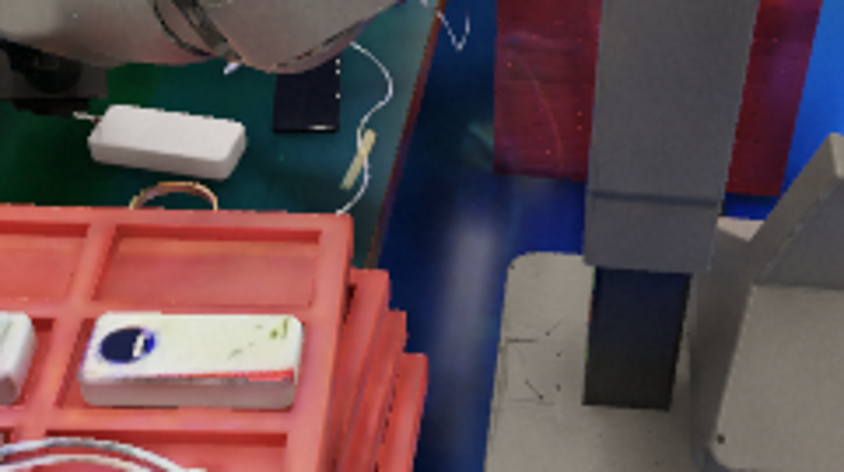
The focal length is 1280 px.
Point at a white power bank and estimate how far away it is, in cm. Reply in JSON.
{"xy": [197, 148], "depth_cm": 134.0}
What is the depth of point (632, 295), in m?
1.631
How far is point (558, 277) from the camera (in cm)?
195.8
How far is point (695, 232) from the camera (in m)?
1.528
